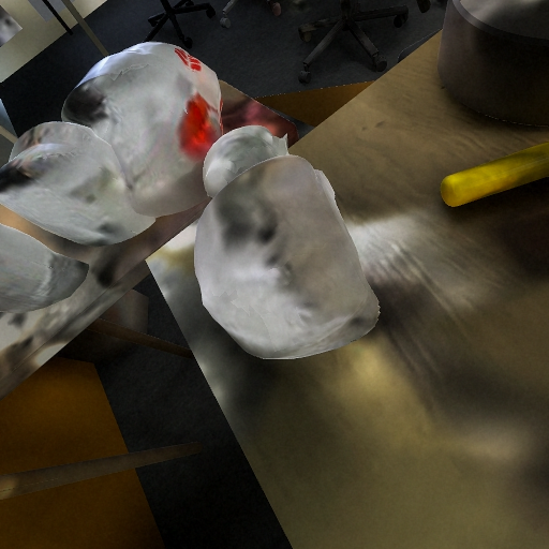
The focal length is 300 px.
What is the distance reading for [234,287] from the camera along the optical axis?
0.139 m

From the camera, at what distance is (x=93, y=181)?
0.273 metres

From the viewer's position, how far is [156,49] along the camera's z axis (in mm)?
287

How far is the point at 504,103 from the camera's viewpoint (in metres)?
0.179

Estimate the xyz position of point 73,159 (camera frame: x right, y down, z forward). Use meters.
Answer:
(-0.174, -0.100, 0.258)

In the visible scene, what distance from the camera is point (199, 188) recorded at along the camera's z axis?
0.304 metres

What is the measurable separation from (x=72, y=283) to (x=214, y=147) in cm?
21.8

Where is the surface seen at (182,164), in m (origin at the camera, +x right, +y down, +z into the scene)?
(-0.087, -0.104, 0.284)

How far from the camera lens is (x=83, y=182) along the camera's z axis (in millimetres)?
269

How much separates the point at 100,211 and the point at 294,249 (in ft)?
0.809

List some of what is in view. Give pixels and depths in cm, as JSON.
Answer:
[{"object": "yellow highlighter", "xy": [464, 188], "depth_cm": 16.1}]

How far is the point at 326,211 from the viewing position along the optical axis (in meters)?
0.139

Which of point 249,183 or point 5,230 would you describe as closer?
point 249,183

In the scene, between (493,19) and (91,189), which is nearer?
(493,19)

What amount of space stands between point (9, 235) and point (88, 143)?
0.364ft

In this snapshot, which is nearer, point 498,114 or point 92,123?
point 498,114

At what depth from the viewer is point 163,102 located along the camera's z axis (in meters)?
0.279

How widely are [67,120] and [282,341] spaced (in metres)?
0.307
